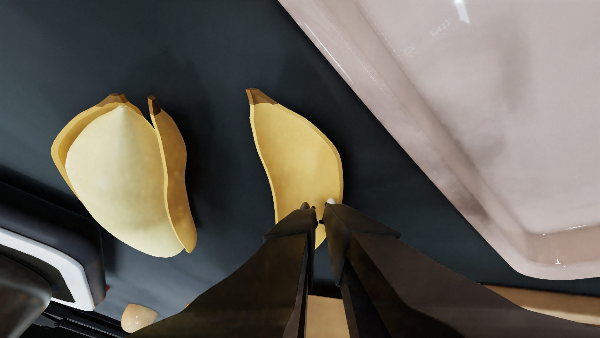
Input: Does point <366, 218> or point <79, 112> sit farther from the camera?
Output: point <79, 112>
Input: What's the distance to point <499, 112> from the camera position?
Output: 0.061 m
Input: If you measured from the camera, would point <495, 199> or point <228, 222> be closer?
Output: point <495, 199>
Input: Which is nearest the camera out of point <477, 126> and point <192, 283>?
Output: point <477, 126>
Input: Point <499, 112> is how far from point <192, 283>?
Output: 0.250 m
